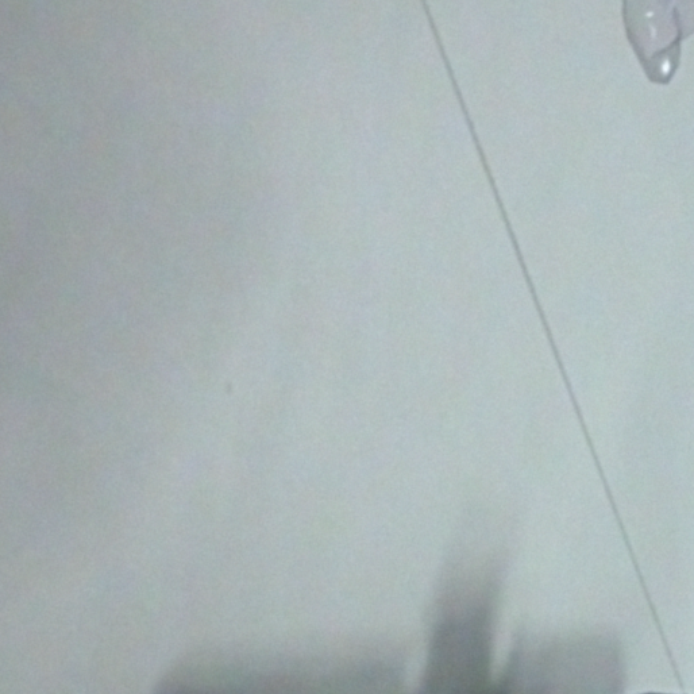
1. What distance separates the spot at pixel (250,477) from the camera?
211 mm
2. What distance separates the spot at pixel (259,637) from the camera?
212 mm
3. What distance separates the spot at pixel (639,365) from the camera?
376 mm
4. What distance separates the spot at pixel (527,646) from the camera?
305 mm
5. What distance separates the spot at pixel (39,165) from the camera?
172 mm
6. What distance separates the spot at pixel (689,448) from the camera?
420 mm
